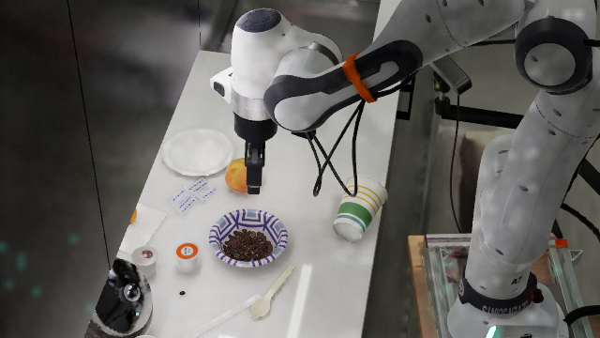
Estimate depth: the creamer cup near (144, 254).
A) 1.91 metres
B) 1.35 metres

A) 1.91 metres

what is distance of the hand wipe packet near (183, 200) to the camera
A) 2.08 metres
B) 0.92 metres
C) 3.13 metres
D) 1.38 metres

A) 2.08 metres

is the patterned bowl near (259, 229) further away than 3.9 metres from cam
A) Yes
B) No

B) No

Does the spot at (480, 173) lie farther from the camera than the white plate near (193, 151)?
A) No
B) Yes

A) No

